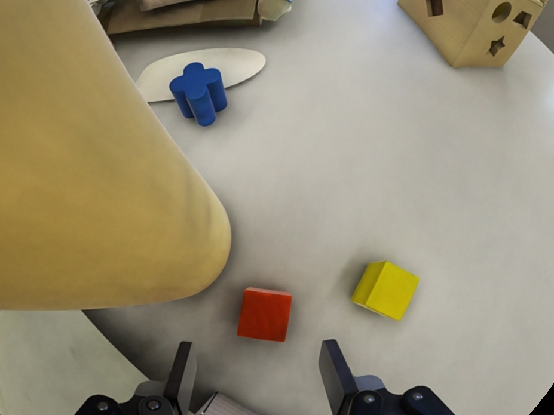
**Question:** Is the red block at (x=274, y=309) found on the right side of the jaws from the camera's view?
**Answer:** yes

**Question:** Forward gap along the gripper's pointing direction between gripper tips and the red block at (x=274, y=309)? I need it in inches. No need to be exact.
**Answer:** 1in

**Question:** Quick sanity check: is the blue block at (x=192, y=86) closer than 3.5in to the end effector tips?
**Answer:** no

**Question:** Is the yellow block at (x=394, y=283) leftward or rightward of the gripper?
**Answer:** right

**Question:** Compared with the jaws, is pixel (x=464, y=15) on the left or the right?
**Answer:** right

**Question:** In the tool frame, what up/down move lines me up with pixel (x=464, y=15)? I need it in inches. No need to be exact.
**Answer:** 10in up

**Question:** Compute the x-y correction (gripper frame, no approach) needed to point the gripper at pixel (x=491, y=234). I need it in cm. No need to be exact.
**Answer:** 22cm to the right, 3cm up

